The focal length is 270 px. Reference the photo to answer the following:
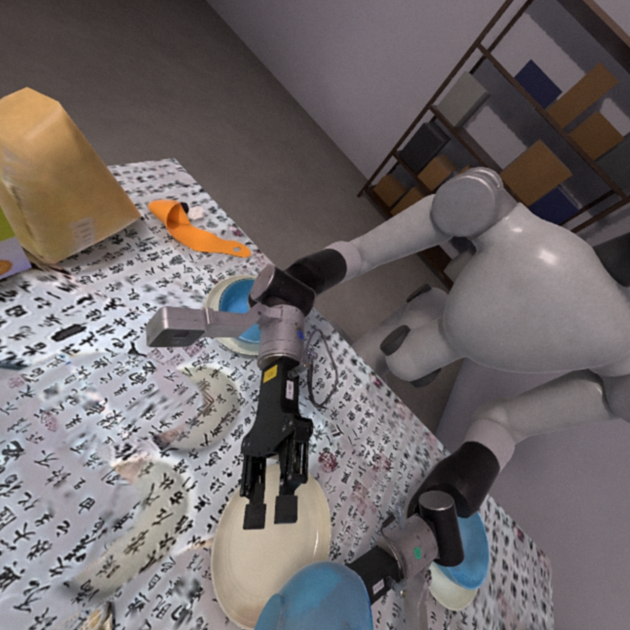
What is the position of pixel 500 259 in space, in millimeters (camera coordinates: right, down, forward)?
(316, -96, 431)

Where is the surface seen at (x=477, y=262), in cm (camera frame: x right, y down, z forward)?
(30.4, -10.0, 47.8)

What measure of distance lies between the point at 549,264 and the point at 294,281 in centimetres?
39.0

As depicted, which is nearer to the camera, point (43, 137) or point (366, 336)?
point (43, 137)

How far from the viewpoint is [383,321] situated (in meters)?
1.062

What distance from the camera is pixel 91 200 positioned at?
45.3 centimetres

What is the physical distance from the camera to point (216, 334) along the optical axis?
31.4 centimetres

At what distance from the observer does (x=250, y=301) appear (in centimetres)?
42.3

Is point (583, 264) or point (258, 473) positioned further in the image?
point (583, 264)

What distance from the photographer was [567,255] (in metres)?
0.376

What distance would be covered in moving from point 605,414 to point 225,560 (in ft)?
2.280

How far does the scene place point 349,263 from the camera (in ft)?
1.876

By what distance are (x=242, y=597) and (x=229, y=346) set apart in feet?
1.252

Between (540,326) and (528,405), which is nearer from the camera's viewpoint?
(540,326)

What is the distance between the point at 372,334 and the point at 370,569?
2.408 feet

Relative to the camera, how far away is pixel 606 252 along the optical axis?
1.221ft

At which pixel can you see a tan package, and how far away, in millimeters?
(45, 156), 370 millimeters

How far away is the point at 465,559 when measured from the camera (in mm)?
604
